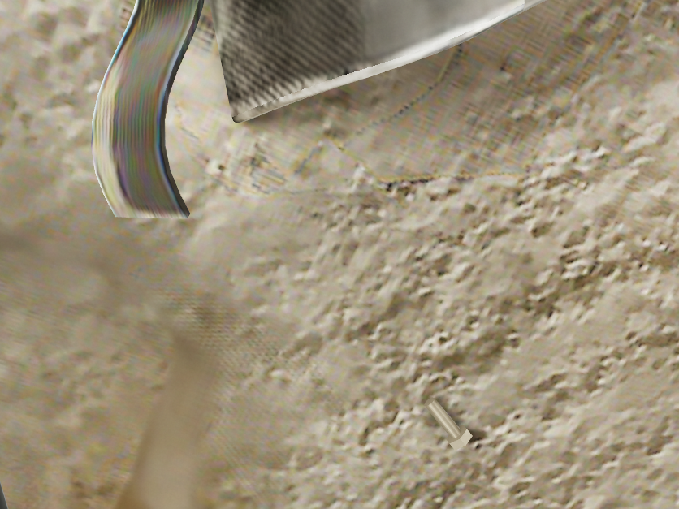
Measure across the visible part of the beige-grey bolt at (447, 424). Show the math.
Real size ≈ 2.8 cm
Opposite edges: (428, 400), (465, 445)
Apparent size = √((465 - 428)² + (445 - 400)²) = 58 px
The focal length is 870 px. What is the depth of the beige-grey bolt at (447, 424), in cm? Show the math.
Depth = focal length · real size / apparent size = 870 · 2.8 / 58 = 42.0 cm
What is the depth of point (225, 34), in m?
0.325
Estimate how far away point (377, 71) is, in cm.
27.1
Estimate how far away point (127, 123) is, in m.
0.229
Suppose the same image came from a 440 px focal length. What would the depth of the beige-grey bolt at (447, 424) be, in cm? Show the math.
Depth = focal length · real size / apparent size = 440 · 2.8 / 58 = 21.2 cm
